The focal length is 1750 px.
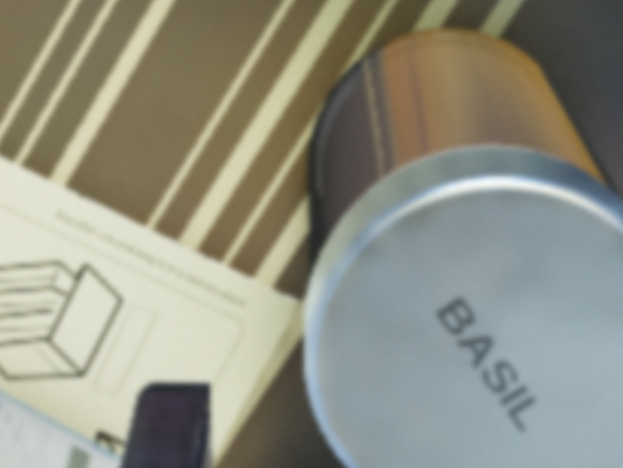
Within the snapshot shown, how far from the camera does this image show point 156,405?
0.155 m

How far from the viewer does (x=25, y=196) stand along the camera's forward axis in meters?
0.290

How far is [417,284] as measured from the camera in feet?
0.657

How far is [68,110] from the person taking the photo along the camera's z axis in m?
0.288

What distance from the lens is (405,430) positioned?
206mm

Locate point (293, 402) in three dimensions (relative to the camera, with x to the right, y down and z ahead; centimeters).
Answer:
(-0.3, 2.9, 30.4)

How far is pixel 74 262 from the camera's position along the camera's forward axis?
0.964 feet

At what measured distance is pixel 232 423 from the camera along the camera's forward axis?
30.3cm

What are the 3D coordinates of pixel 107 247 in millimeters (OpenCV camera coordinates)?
(-34, 2, 293)

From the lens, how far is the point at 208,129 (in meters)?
0.289

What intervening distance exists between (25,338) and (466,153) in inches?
4.59

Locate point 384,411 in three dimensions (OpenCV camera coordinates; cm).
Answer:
(0.9, 2.1, 20.5)

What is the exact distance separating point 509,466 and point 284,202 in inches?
3.79

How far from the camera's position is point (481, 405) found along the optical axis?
205mm
